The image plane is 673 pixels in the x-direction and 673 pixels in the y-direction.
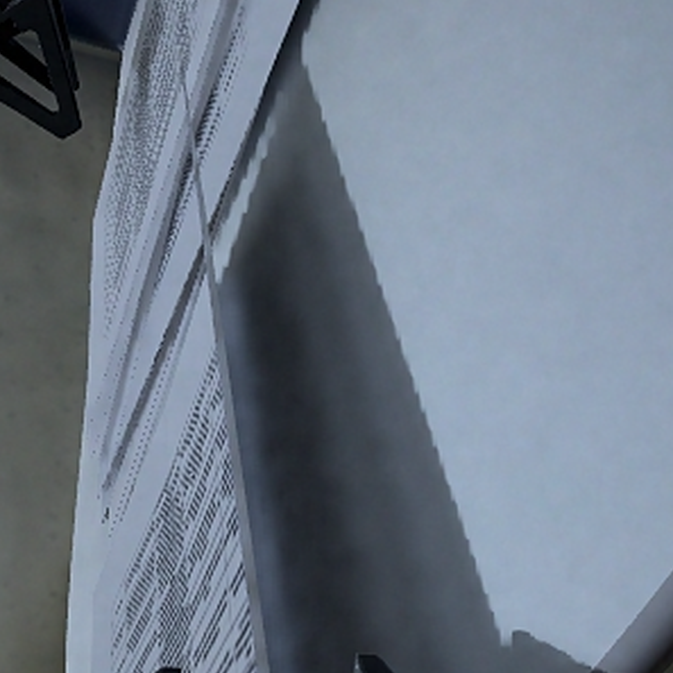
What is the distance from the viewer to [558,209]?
0.425 feet

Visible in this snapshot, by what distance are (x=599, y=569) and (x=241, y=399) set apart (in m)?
0.16

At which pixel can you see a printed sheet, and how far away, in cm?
(118, 245), 47.1 cm

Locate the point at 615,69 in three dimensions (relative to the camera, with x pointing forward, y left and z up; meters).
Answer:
(0.124, -0.038, 0.037)

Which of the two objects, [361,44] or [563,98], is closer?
[563,98]

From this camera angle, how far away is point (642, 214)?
0.11m

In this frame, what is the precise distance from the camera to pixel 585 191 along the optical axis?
0.12 metres

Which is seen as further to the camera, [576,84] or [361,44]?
[361,44]

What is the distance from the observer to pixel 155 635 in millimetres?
298

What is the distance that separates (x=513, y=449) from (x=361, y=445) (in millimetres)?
52

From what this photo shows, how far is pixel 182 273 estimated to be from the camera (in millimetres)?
335

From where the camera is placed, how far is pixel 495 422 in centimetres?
13.4

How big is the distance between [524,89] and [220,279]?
175mm

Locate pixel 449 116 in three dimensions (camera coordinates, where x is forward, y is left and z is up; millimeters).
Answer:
(165, -21, 42)

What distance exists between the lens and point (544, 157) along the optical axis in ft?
0.44

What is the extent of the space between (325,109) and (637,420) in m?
0.15

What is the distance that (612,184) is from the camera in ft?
0.39
